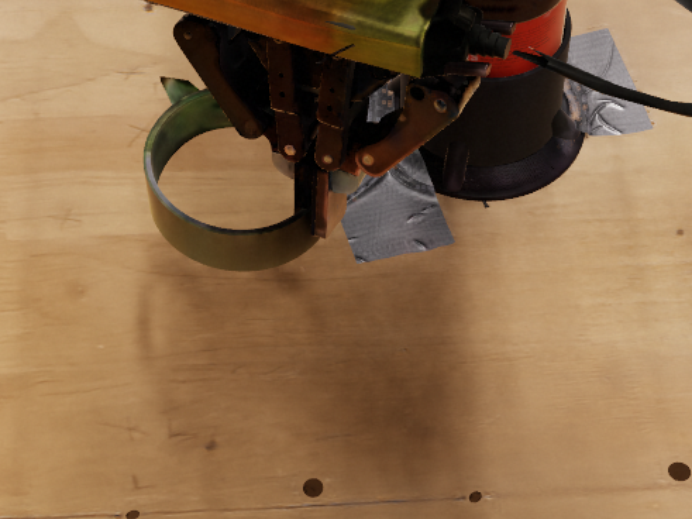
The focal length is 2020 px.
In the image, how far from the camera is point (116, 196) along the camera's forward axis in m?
0.964

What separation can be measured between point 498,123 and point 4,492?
285mm

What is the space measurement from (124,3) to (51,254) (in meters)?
0.167

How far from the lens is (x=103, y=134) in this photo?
988 mm

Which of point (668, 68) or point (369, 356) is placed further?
point (668, 68)

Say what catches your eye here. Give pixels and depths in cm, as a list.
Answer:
- tape roll (279,247): 84.8 cm

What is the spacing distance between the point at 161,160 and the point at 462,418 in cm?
17.5

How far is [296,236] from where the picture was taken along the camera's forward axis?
0.850 meters

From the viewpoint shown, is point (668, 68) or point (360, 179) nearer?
point (360, 179)

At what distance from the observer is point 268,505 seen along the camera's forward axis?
2.830 ft

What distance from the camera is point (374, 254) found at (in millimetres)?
947

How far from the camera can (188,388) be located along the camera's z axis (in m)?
0.898

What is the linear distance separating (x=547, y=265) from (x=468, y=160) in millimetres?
65

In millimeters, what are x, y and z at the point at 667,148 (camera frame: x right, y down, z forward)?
(158, -54, 992)

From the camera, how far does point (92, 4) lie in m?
1.042

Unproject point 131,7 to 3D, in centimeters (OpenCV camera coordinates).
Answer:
(-11.1, -13.0, 104.2)

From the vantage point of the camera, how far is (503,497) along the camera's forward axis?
2.849 feet

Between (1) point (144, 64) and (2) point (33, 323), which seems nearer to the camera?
(2) point (33, 323)
